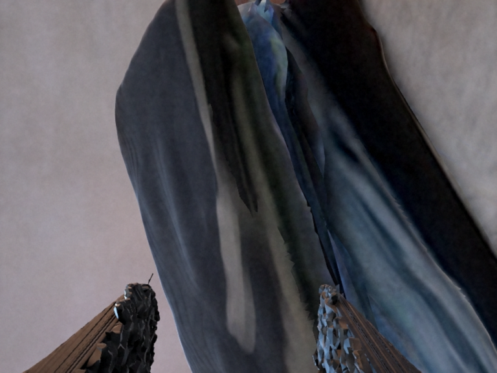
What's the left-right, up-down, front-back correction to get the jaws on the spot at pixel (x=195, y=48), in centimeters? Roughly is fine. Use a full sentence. To bring the fingertips to the spot at pixel (x=195, y=48), the gripper must move 3 cm to the left, 3 cm up and 15 cm forward.
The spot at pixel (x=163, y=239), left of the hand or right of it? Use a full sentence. To grasp the spot at pixel (x=163, y=239), the jaws have to slide left.
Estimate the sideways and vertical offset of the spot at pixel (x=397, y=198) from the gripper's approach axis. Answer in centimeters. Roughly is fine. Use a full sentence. It's 10 cm to the right and 6 cm down in the gripper's frame.
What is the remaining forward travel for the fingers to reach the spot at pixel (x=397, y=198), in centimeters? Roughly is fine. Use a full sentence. The approach depth from the fingertips to the spot at pixel (x=397, y=198) is about 15 cm.
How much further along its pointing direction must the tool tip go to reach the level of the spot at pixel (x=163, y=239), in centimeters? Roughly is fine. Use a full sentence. The remaining forward travel before the fingers are even with the spot at pixel (x=163, y=239) is 21 cm.
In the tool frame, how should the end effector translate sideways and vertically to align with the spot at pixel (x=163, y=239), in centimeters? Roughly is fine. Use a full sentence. Move the gripper 7 cm to the left and 13 cm down.
